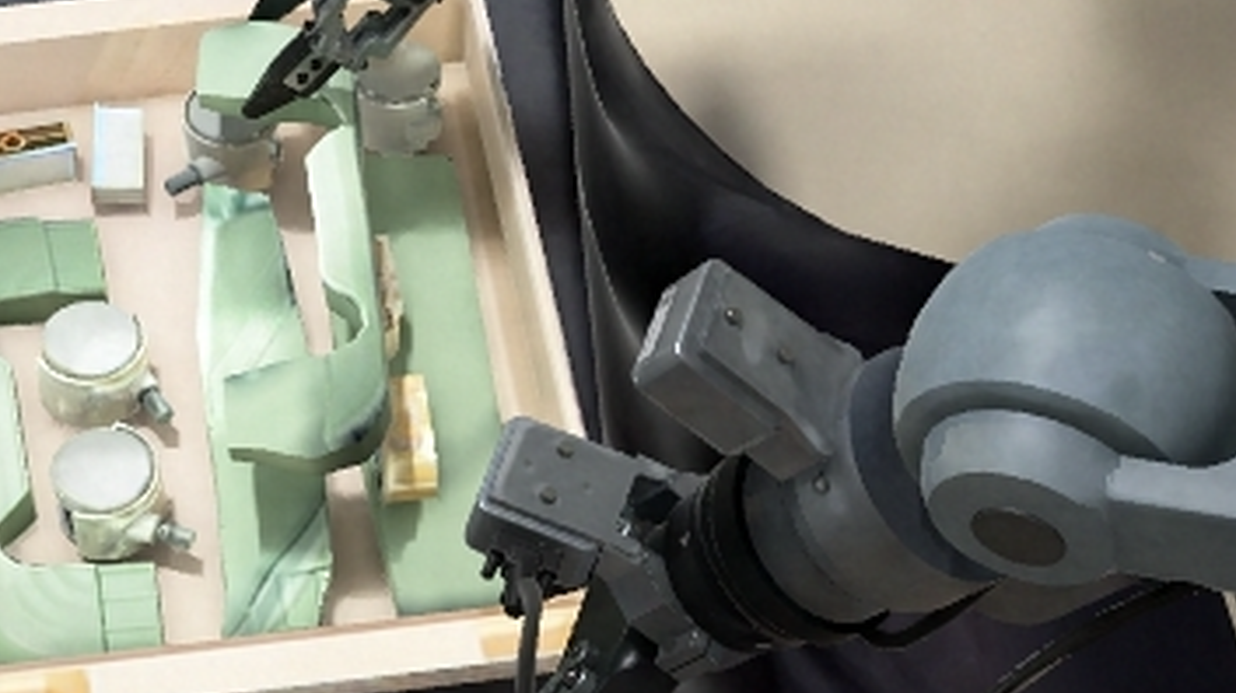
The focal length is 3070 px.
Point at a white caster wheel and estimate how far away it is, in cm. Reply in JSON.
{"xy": [82, 337], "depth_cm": 133.8}
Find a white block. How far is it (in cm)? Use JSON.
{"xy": [127, 159], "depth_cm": 143.7}
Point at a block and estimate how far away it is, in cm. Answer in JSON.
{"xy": [26, 145], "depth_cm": 144.1}
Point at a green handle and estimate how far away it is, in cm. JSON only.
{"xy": [313, 418], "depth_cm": 123.3}
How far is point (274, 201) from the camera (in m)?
1.44
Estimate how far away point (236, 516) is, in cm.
128.9
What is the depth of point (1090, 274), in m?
0.84
